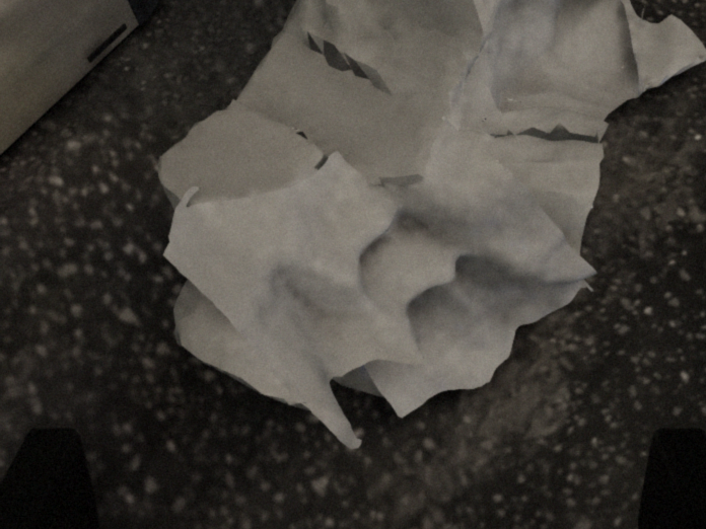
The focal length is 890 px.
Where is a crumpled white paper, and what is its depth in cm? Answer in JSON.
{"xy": [389, 93], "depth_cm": 17.3}
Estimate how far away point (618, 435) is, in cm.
19.7
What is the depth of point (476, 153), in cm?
15.9
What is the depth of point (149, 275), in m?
0.21
